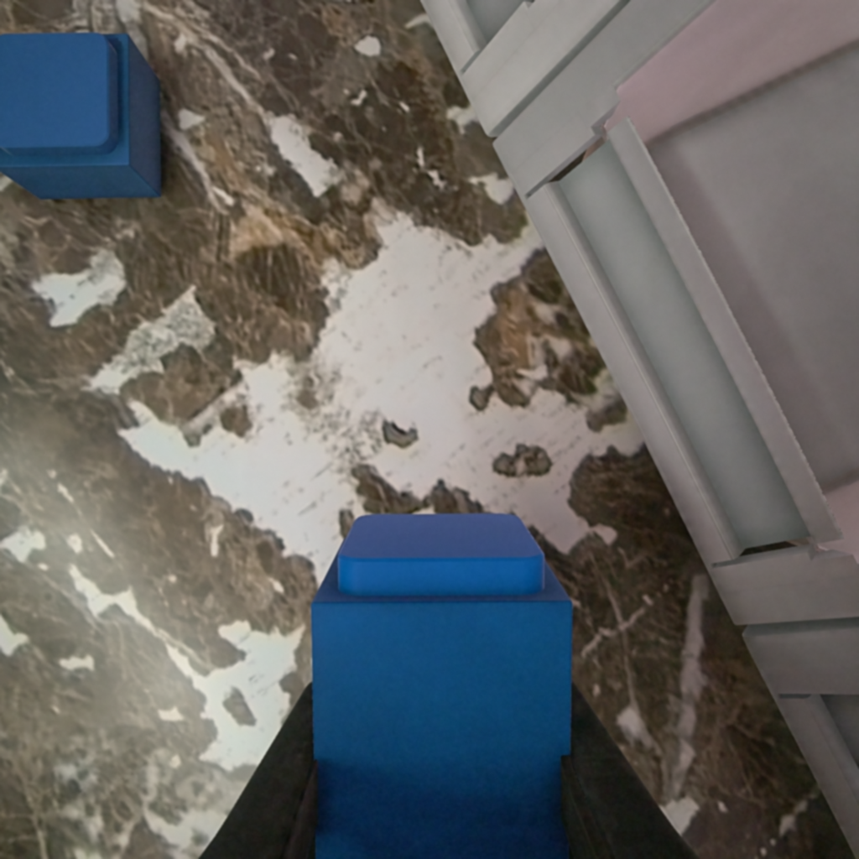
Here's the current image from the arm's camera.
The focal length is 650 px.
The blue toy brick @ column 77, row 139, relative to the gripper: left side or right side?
left
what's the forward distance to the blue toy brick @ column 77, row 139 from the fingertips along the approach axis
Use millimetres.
94 mm
